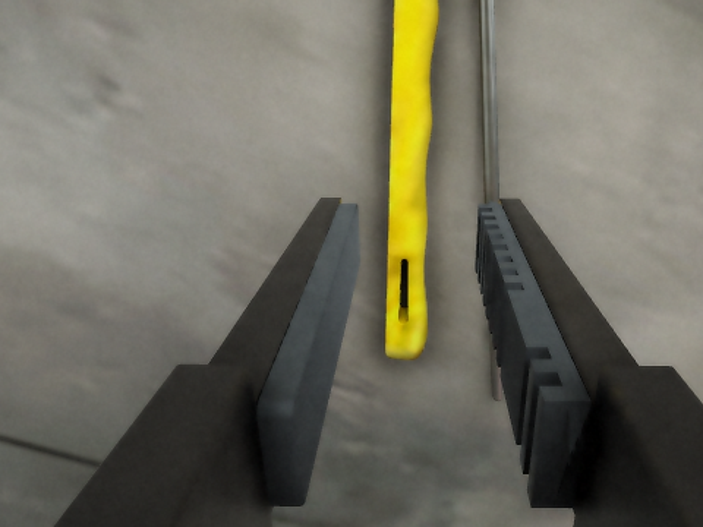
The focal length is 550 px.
1. Relative to the hand, does the thin metal rod at (489, 154) fall on the left or right? Answer in a sentence.
To center on the thin metal rod at (489, 154), the arm must translate right.
2. Relative to the hand, does pixel (110, 150) fall on the left or right? Answer in a sentence.
To center on pixel (110, 150), the arm must translate left.
3. Relative to the hand, does pixel (138, 354) fall on the left or right? Answer in a sentence.
To center on pixel (138, 354), the arm must translate left.
4. Figure out the three-component gripper-frame offset to pixel (388, 390). (Unit: cm) A rough figure will do. Answer in a sentence.
In gripper coordinates, the offset from the fingertips to pixel (388, 390) is 1 centimeter to the left, 7 centimeters down and 4 centimeters forward.
5. In the gripper's own coordinates, how far up or down is pixel (138, 354) from its approach axis? (Unit: cm) A rough figure will do. Answer in a sentence.
For the arm to point straight at pixel (138, 354), its up/down shift in the gripper's own frame is 5 centimeters down.
6. How deep is pixel (110, 150) relative to the fingertips, in the gripper's pointing direction? (Unit: cm) A rough figure will do. Answer in a sentence.
In the pointing direction, the distance still to close between the jaws and pixel (110, 150) is 4 centimeters.
